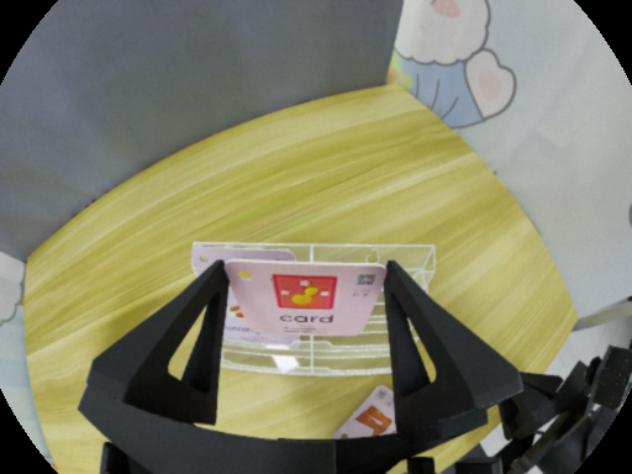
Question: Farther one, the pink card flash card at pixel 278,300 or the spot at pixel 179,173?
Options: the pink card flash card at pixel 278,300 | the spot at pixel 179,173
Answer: the spot at pixel 179,173

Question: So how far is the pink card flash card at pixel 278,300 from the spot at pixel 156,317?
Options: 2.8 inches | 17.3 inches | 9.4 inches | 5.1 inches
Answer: 2.8 inches

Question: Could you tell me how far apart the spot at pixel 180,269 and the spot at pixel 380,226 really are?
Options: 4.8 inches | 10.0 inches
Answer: 10.0 inches

